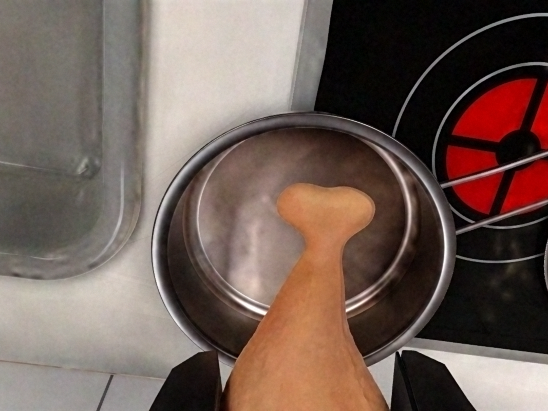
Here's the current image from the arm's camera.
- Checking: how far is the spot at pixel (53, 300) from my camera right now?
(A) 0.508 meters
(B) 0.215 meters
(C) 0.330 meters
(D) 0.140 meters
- B
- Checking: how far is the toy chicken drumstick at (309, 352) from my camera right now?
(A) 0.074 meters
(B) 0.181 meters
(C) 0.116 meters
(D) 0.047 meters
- C
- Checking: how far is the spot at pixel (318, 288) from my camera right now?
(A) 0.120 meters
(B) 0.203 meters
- A
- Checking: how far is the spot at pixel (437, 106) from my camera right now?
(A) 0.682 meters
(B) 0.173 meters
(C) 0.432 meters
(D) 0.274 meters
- B
